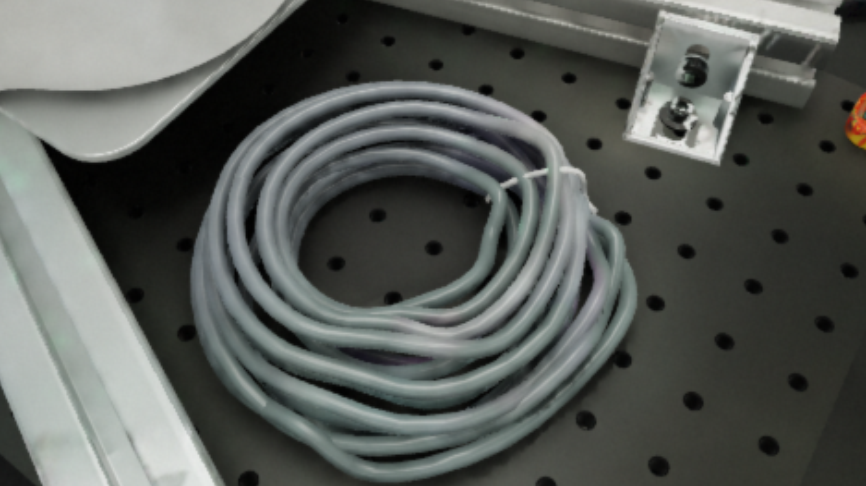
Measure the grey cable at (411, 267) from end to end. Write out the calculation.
Physical size ≈ 13.3 cm
Edges: (229, 389), (568, 163)
Size in pixels = √((568 − 229)² + (389 − 163)²) = 407 px
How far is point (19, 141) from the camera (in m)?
0.299
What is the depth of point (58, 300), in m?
0.275
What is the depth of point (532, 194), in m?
0.299
